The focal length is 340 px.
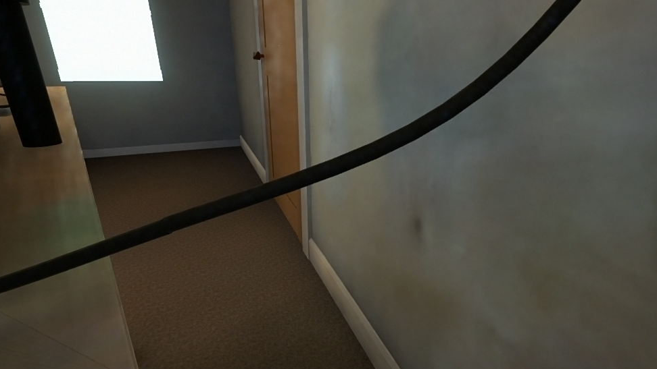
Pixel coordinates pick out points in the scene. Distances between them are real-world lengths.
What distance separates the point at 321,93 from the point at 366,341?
0.90 metres

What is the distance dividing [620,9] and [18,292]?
20.99 inches

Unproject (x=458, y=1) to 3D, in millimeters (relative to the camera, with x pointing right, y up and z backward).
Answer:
(230, 320, -577)

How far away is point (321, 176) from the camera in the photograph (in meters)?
0.08

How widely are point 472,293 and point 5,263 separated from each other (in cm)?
64.9

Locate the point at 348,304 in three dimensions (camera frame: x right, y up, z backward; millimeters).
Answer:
(83, -440, -1242)

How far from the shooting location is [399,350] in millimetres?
937

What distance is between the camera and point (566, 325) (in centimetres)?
44.6

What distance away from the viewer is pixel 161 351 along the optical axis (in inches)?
47.55

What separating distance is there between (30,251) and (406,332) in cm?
88.4

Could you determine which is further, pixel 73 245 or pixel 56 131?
pixel 56 131

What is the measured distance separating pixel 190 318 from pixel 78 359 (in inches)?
55.19

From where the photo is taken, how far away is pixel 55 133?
1.147 ft

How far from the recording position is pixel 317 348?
1173mm

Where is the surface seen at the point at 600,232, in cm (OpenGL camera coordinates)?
(34.0, -6.0, -38.9)

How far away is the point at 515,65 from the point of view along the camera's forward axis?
67 millimetres

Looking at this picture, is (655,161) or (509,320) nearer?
(655,161)

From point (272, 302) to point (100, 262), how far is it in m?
1.35

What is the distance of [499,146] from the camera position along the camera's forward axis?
526 mm

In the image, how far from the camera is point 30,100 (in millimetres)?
330

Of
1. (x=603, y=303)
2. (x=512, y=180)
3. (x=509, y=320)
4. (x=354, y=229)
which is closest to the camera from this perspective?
(x=603, y=303)

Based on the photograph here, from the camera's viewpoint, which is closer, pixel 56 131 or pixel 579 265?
pixel 56 131

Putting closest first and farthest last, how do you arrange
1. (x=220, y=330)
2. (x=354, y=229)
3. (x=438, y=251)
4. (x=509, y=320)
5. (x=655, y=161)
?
(x=655, y=161), (x=509, y=320), (x=438, y=251), (x=354, y=229), (x=220, y=330)
